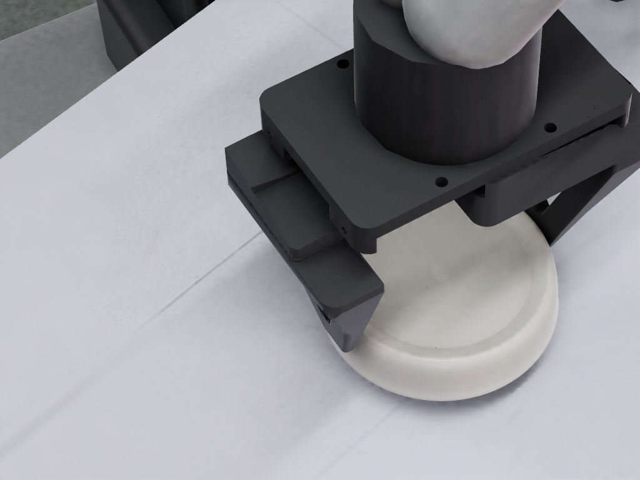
How far does the spot at x=410, y=229 lie from the point of view of this shot?
Answer: Around 727 mm.
What's the depth to the spot at x=510, y=463?
Answer: Around 705 mm.
Can you tell me whether the spot at x=12, y=342 or the spot at x=570, y=135 is closer to the camera?
Answer: The spot at x=570, y=135.
